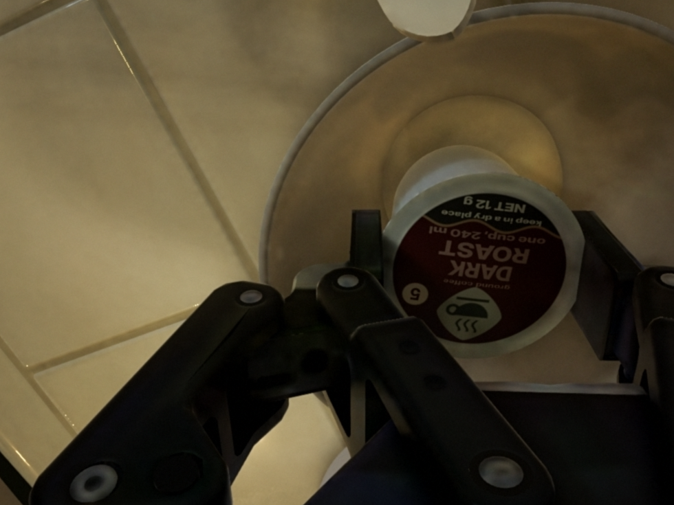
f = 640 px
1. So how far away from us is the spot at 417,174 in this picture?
approx. 17 cm
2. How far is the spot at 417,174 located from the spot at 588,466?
approx. 10 cm
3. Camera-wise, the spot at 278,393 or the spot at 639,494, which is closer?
the spot at 639,494
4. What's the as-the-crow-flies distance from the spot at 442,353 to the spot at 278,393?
approx. 4 cm
